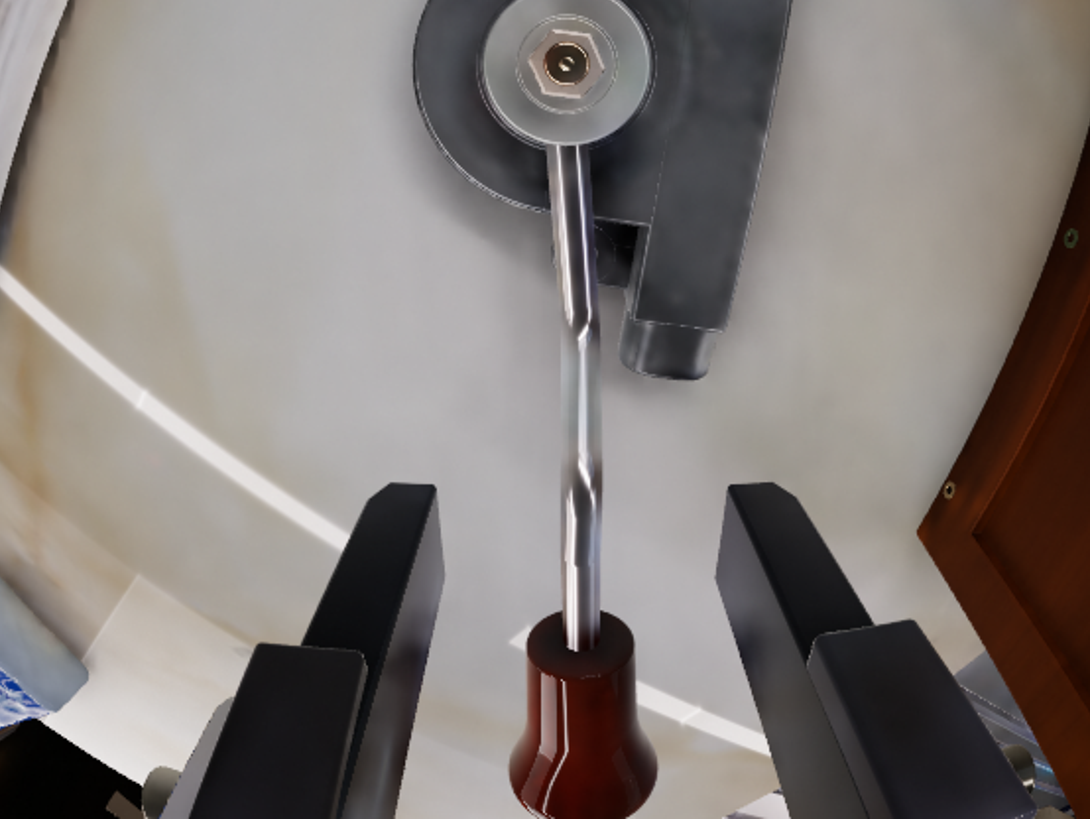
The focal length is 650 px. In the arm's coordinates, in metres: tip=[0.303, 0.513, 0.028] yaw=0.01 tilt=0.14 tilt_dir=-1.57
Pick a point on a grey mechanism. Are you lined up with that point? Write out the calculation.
Grey mechanism: pixel (652, 22)
Where the gripper would land: (578, 335)
Error right in the picture ≈ 0.017 m
Error up in the picture ≈ 0.073 m
Picture right, in the arm's axes = (cos(yaw), sin(yaw)) = (cos(0.01), sin(0.01)) = (1.000, 0.010)
Picture up, in the arm's axes = (-sin(yaw), cos(yaw)) = (-0.010, 1.000)
Move = error right · picture right + error up · picture up = 0.017 · (1.000, 0.010) + 0.073 · (-0.010, 1.000) = (0.016, 0.073) m
New position = tip + move = (0.303, 0.513) + (0.016, 0.073) = (0.319, 0.586) m
Length of the move = √(0.016² + 0.073²) = 0.075 m
Lined up (within 0.02 m)? 0.075 ≥ 0.02, so no
